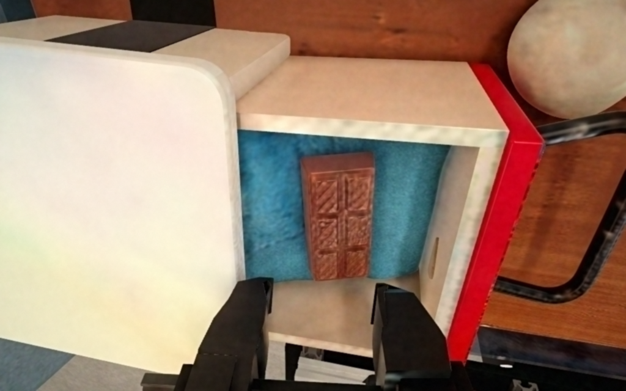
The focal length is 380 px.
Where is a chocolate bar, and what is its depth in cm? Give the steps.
Location: (334, 255)
Opposite edges: (304, 219), (372, 214)
Size in pixels = sqrt((372 - 304)**2 + (219 - 214)**2) = 68 px
True size ~ 3.1 cm
Distance = focal length * true size / size in pixels = 380 * 3.1 / 68 = 17.3 cm
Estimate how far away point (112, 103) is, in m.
0.106
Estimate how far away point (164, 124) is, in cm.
10.6
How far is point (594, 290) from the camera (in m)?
0.226
